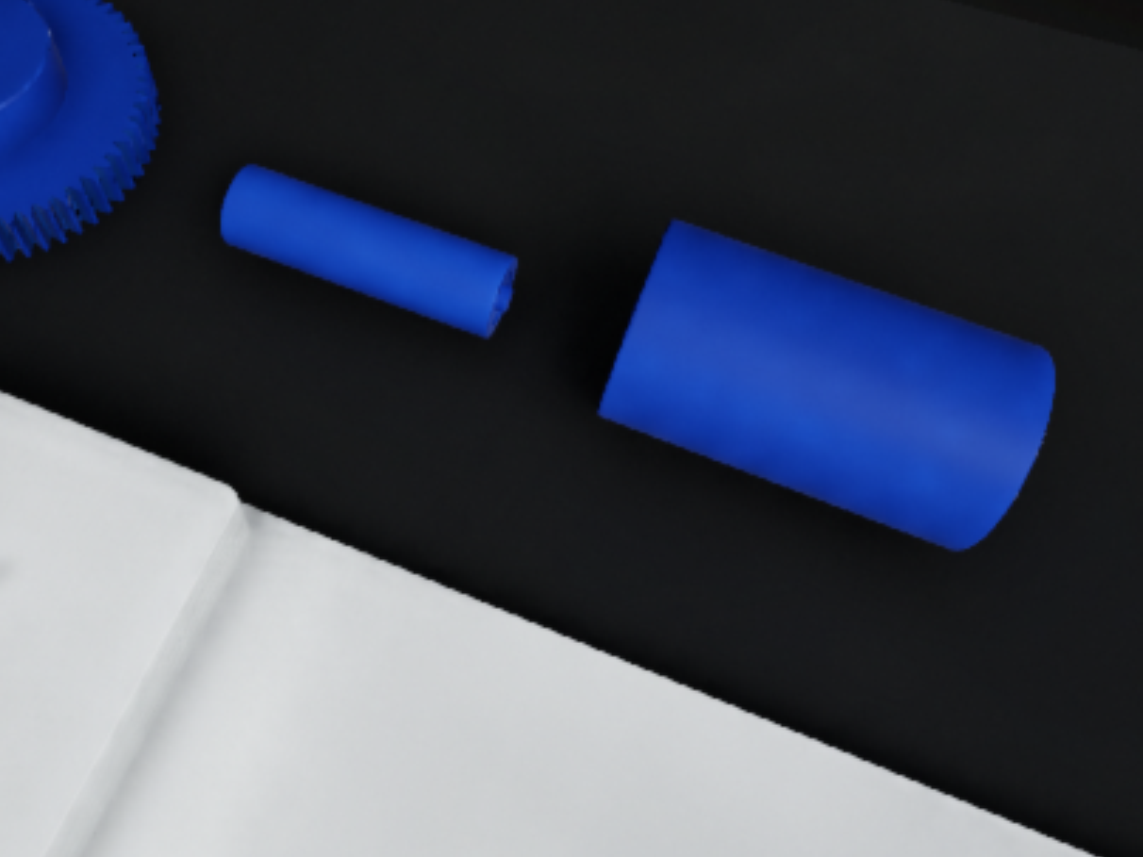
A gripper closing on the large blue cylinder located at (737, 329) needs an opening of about 3 centimetres.
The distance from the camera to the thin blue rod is 18 centimetres.
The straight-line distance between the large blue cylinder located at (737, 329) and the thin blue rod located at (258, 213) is 8 centimetres.
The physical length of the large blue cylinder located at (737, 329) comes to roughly 6 centimetres.
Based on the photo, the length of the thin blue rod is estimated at 5 centimetres.
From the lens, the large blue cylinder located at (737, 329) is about 15 centimetres away.
